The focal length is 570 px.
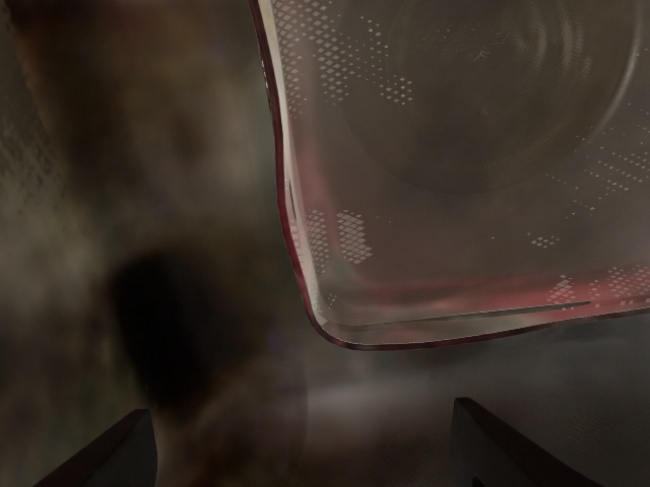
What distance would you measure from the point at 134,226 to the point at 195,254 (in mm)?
33

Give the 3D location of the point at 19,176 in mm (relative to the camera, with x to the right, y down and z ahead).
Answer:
(-103, -23, 191)

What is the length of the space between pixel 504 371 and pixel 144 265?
0.670 ft

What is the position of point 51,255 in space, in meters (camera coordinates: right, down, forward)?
(-0.099, 0.004, 0.206)

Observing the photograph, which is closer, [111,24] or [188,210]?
[111,24]

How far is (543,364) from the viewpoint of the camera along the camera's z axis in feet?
1.05

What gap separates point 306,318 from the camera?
299 millimetres

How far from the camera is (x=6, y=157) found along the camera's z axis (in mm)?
185

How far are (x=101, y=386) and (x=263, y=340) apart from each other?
94 millimetres

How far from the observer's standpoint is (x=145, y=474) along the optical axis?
0.10m

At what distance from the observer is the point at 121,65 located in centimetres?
22.5

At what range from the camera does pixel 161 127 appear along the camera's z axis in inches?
9.48

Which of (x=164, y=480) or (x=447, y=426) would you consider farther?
(x=447, y=426)

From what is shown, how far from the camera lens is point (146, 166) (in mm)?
248

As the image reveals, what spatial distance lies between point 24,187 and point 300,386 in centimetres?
18.8

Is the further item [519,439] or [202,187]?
[202,187]

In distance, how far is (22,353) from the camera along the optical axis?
0.18 meters
